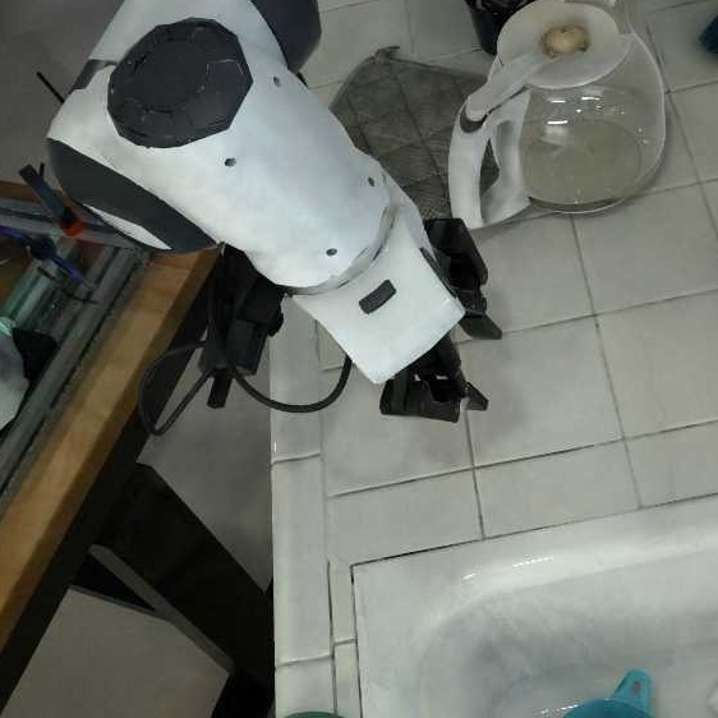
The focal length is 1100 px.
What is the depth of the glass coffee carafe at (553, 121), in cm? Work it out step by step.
Real span ≈ 17.0 cm
Edges: (536, 0), (566, 213)
Span in the image = √((566 − 536)² + (213 − 0)²) = 215 px
Depth = focal length × real span ÷ span in the image = 1100 × 17.0 ÷ 215 = 87.0 cm
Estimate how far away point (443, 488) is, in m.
0.801
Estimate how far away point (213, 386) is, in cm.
65.3
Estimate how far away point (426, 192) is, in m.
0.955
